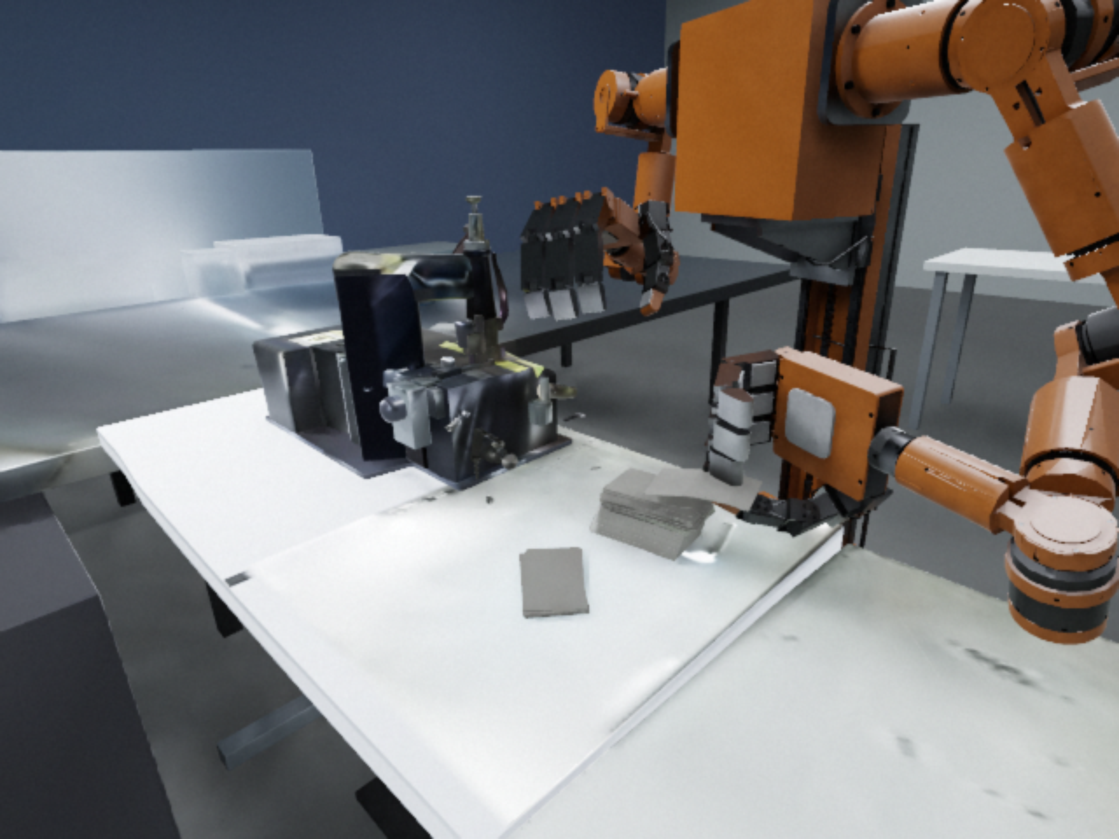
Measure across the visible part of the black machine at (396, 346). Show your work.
Physical size ≈ 34.2 cm
Edge pixels: (355, 251), (458, 491)
Size in pixels = √((458 - 355)² + (491 - 251)²) = 261 px
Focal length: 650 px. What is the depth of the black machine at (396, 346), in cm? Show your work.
Depth = focal length × physical size / size in pixels = 650 × 34.2 / 261 = 85.2 cm
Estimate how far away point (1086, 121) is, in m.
0.609
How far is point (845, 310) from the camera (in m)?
1.218
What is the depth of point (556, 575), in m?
0.673
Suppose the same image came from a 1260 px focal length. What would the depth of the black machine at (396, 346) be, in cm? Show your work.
Depth = focal length × physical size / size in pixels = 1260 × 34.2 / 261 = 165.1 cm
